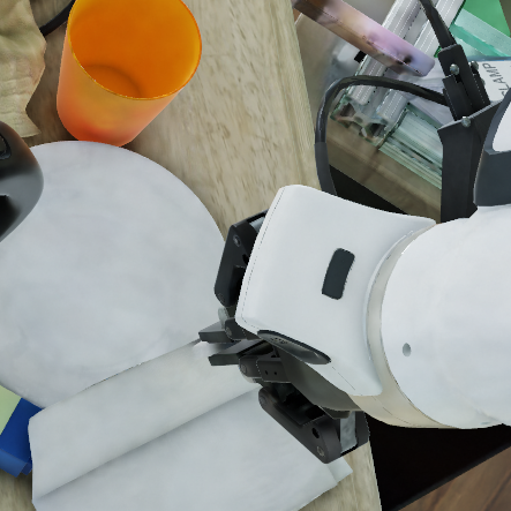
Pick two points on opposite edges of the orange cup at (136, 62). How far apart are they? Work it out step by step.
True size ≈ 7.6 cm
Edges: (62, 51), (195, 72)
Size in the image = √((195 - 62)² + (72 - 51)²) = 135 px
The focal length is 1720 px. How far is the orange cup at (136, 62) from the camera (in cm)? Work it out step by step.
Depth = focal length × true size / size in the image = 1720 × 7.6 / 135 = 96.8 cm
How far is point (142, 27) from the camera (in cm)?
100.9
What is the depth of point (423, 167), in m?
1.155
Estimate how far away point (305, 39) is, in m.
1.177
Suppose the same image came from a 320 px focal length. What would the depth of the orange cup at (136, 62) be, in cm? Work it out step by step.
Depth = focal length × true size / size in the image = 320 × 7.6 / 135 = 18.0 cm
